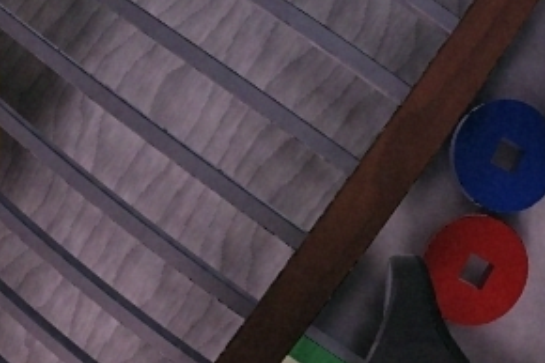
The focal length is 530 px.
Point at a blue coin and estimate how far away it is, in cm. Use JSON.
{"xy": [485, 192], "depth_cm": 13.2}
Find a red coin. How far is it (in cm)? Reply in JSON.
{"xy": [495, 237], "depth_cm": 13.3}
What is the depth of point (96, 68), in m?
0.11
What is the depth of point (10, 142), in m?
0.11
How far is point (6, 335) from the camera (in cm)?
11.1
